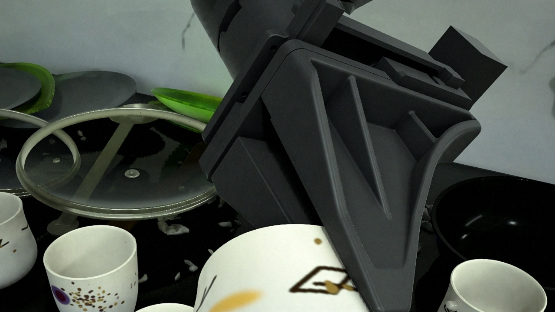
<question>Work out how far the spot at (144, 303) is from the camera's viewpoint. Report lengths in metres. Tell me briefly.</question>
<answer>The spot at (144, 303) sits 0.458 metres from the camera.</answer>
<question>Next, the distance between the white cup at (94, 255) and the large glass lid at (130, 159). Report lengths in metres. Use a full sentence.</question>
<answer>distance from the white cup at (94, 255) to the large glass lid at (130, 159) is roughly 0.195 metres</answer>
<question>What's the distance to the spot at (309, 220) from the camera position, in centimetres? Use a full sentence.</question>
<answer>The spot at (309, 220) lies at roughly 15.9 centimetres from the camera.</answer>
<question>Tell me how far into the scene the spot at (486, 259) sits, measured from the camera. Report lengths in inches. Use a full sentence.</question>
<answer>The camera is separated from the spot at (486, 259) by 16.3 inches.</answer>
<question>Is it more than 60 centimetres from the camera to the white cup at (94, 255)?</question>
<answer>No.</answer>
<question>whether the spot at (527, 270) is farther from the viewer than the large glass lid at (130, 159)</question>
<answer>No.</answer>
